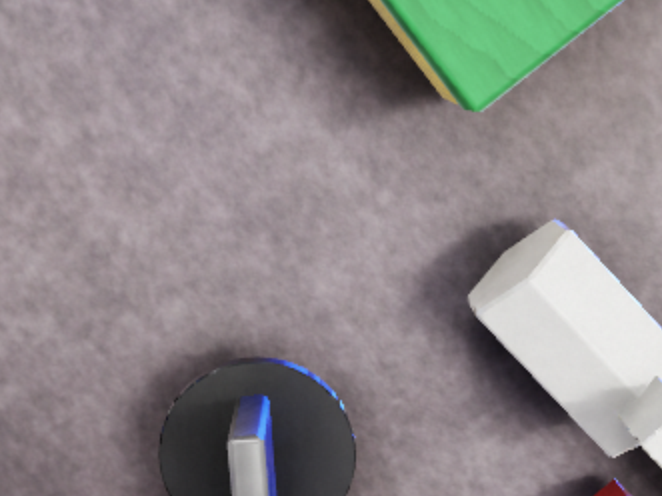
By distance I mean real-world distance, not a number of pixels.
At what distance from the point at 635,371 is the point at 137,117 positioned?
0.271 ft

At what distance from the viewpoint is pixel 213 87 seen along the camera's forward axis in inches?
6.82

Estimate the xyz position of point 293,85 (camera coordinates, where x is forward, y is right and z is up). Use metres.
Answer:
(0.173, -0.006, 0.025)

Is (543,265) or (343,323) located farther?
(343,323)

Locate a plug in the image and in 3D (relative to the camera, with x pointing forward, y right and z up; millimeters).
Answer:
[283, 461], at (171, -7, -32)

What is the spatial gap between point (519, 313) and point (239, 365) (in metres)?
0.042

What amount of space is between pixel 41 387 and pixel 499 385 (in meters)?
0.074

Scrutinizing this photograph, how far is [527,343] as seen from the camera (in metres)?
0.161

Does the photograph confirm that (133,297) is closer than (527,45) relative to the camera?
No

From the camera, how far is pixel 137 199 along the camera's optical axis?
17.6 cm

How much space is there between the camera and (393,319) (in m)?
0.180

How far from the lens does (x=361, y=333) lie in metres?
0.181

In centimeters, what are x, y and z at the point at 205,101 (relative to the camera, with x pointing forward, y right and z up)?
(17.4, -1.9, 2.2)

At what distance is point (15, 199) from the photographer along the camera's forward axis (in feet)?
0.577

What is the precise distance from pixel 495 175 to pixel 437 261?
0.016 m

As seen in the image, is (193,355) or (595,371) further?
(193,355)

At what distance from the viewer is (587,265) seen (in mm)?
160

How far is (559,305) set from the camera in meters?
0.157
